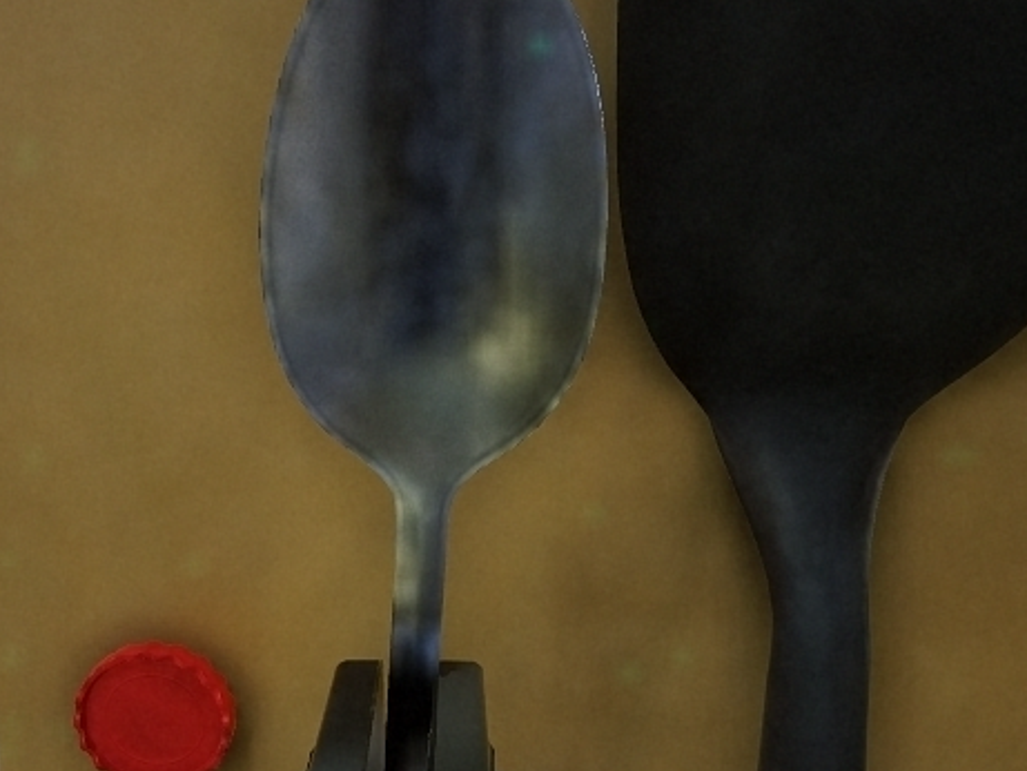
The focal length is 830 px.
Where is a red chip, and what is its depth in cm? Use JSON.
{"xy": [123, 703], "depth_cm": 17.0}
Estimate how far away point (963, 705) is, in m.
0.175
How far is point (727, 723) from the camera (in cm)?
17.6
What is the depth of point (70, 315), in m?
0.154
